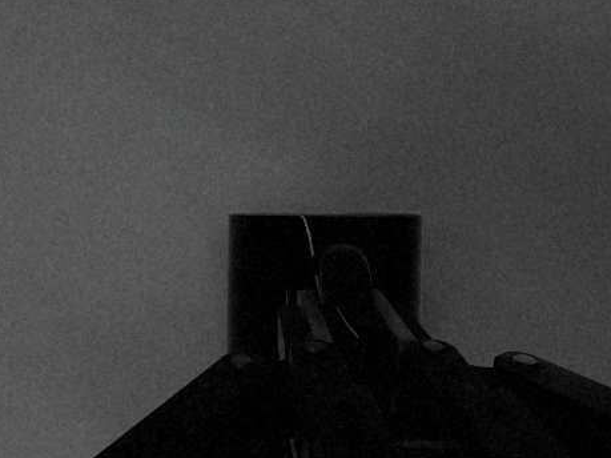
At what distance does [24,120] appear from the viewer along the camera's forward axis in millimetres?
282

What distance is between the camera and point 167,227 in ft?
0.923

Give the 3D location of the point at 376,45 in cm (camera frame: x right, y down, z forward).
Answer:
(3.8, -11.4, 32.1)

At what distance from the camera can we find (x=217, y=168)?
292 millimetres

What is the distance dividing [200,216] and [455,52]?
186 millimetres

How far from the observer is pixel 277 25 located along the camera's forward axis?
0.316 meters

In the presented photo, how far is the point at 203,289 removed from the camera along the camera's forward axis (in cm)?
27.7

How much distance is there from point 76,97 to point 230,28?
0.108 meters

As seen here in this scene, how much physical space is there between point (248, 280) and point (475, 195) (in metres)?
0.171

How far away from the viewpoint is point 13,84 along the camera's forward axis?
0.938 ft

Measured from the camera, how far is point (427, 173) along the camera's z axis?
30.8 centimetres

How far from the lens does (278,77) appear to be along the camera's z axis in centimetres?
30.9

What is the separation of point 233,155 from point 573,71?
0.683ft

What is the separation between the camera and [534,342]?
0.296 m

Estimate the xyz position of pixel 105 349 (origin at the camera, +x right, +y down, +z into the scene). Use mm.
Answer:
(-117, 69, 262)

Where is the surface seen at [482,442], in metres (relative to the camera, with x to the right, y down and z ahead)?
(0.027, 0.035, 0.088)
